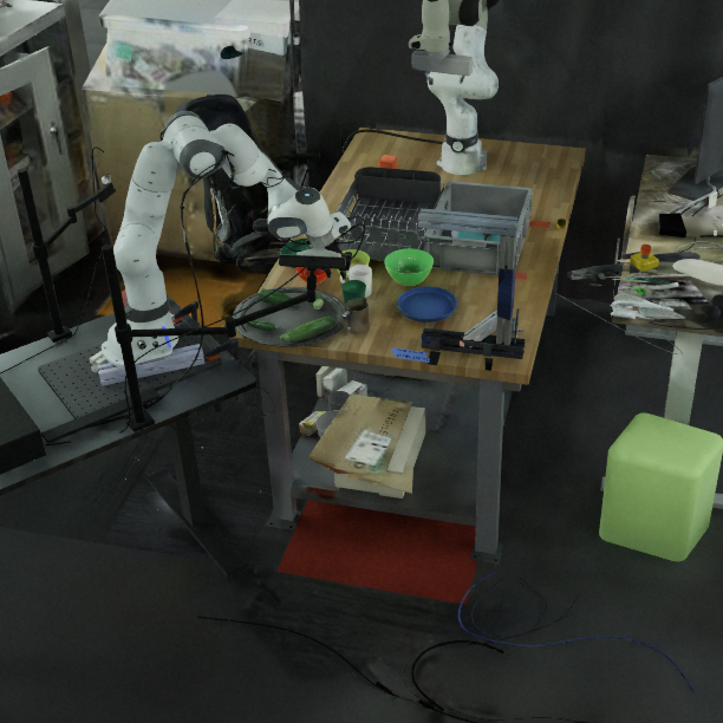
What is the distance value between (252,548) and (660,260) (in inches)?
64.30

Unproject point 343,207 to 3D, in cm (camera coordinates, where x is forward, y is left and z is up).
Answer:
(401.5, 6.2, 52.4)

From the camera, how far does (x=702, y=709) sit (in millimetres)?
3326

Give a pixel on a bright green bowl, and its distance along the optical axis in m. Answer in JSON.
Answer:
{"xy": [415, 261], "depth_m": 3.834}

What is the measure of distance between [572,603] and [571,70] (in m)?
2.00

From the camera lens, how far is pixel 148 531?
399.2 centimetres

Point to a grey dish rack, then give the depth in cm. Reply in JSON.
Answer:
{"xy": [395, 236], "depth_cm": 382.2}

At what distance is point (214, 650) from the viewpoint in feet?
11.69

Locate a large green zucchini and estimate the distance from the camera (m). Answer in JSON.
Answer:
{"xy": [300, 331], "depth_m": 3.515}

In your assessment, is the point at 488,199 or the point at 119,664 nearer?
the point at 119,664

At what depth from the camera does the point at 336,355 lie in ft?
11.51

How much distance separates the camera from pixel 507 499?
4056 mm

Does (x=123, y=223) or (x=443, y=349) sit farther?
(x=443, y=349)

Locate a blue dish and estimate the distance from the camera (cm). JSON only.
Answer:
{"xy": [428, 306], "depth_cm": 366.6}

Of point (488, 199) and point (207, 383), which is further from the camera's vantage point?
point (488, 199)

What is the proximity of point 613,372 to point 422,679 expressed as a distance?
1.68 m

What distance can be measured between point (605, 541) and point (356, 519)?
83.0 cm

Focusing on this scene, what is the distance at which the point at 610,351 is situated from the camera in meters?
4.74

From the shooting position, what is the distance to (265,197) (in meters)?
4.63

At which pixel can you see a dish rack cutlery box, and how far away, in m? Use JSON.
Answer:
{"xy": [372, 188], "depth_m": 4.107}

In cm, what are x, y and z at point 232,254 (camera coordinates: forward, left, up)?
(446.2, 48.9, 40.4)

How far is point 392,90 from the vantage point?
467.4cm
